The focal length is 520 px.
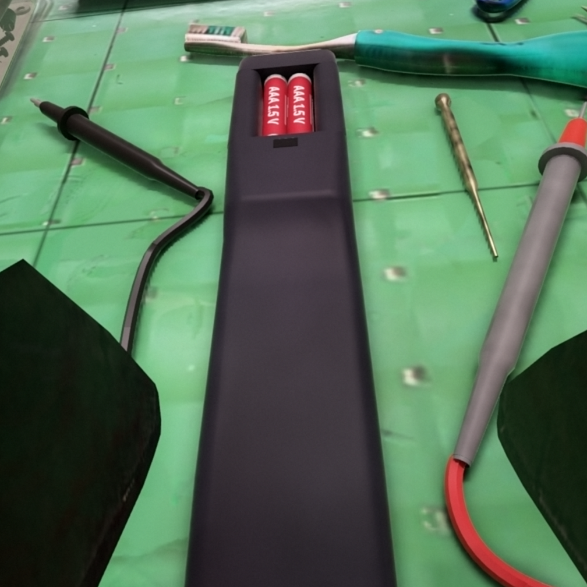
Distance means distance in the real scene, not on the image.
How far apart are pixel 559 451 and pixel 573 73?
191 mm

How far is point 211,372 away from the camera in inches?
5.64

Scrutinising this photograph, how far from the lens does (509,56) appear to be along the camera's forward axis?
220mm

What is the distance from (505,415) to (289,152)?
120mm

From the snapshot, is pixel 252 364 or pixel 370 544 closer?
pixel 370 544

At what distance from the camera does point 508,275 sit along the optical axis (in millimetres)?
158

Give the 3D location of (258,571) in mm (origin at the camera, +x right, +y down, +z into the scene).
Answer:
(-8, 59, 111)

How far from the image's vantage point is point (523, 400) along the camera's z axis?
0.295ft

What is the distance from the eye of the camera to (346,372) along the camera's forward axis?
138mm

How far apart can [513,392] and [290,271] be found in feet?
0.271

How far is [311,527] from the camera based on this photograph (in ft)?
0.379

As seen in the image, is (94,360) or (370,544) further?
(370,544)

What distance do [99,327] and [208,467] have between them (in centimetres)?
6.6

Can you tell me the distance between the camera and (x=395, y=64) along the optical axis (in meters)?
0.234

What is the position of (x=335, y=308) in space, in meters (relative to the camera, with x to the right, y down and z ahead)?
(0.012, 0.004, 0.152)

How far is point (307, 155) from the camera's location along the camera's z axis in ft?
0.598

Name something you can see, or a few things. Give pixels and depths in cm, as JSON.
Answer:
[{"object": "black multimeter probe", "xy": [70, 120], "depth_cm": 22.4}, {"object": "small screwdriver", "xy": [444, 100], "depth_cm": 21.7}, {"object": "grey multimeter probe", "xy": [543, 214], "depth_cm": 16.6}, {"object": "black remote control", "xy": [313, 446], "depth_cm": 12.6}]

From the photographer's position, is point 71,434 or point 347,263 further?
point 347,263
